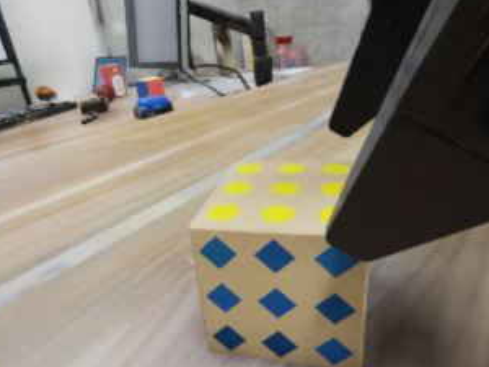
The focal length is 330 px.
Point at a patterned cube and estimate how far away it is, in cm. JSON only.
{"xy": [317, 292], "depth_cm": 10.5}
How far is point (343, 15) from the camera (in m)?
1.228
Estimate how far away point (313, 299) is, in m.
0.106
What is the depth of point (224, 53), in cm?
131.4
